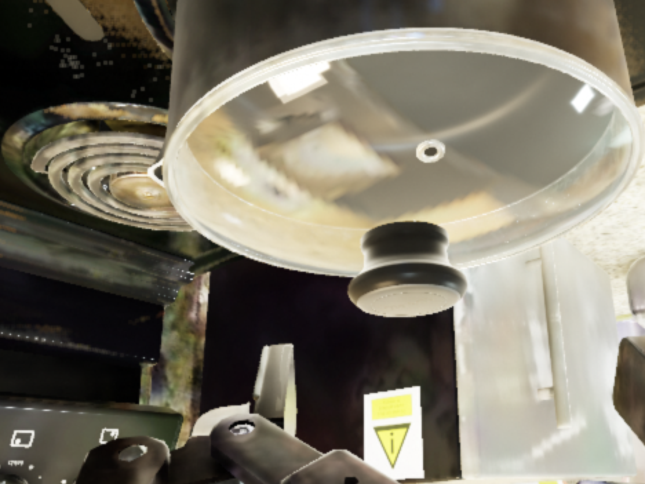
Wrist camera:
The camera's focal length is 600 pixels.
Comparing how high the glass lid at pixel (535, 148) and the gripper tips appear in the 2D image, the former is higher.
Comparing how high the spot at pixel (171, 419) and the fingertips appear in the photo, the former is lower.
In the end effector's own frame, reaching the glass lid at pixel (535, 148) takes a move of 4.1 centimeters to the right, 5.0 centimeters up and 6.3 centimeters forward.
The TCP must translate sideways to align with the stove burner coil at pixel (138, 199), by 17.9 centimeters to the left.
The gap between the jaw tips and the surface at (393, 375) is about 34.4 centimeters.
